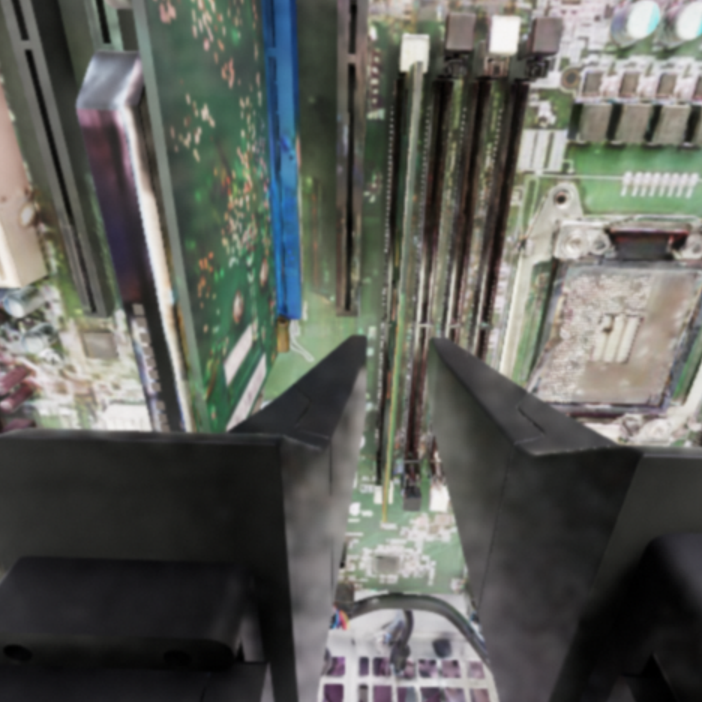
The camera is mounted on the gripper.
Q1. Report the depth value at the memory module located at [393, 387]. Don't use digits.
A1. one hundred twenty-seven millimetres

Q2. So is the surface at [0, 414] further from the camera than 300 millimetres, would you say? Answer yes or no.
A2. no

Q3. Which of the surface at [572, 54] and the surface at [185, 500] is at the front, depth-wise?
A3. the surface at [185, 500]

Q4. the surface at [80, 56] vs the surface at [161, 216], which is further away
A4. the surface at [80, 56]

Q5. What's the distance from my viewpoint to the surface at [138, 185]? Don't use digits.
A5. sixty-eight millimetres

